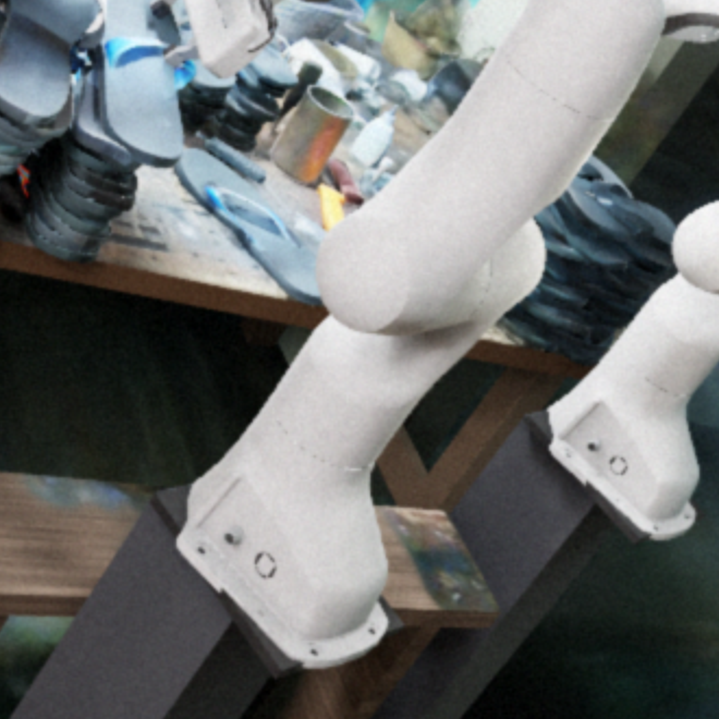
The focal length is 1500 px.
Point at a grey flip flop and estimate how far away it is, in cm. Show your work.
Position in the image: (123, 51)
Edge pixels: (98, 68), (187, 83)
Size in the image = √((187 - 98)² + (83 - 68)²) = 90 px
Physical size ≈ 10.1 cm
Distance = focal length × physical size / size in the image = 1500 × 10.1 / 90 = 168.3 cm
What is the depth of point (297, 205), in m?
2.001
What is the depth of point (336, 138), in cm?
204.0
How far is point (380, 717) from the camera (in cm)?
200.0
